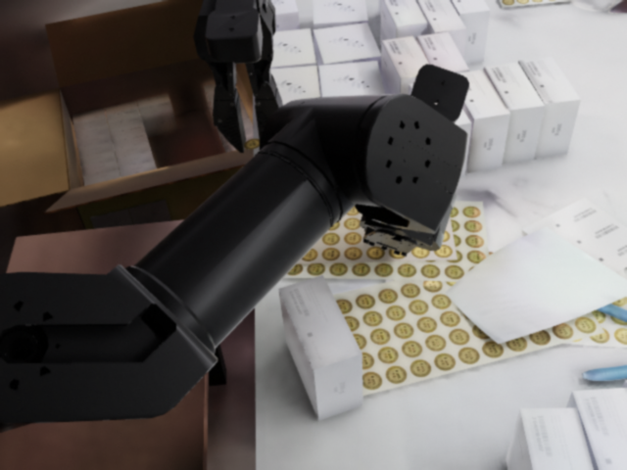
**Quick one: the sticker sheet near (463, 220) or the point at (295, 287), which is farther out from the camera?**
The sticker sheet near (463, 220).

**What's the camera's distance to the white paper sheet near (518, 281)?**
794 mm from the camera.

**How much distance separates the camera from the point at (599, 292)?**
Estimated at 768 mm.

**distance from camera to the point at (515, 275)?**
It's about 800 mm away.

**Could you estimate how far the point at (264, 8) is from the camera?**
Close to 726 mm.

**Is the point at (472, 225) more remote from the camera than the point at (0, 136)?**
nope

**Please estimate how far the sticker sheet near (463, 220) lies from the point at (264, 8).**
Estimated: 347 mm.

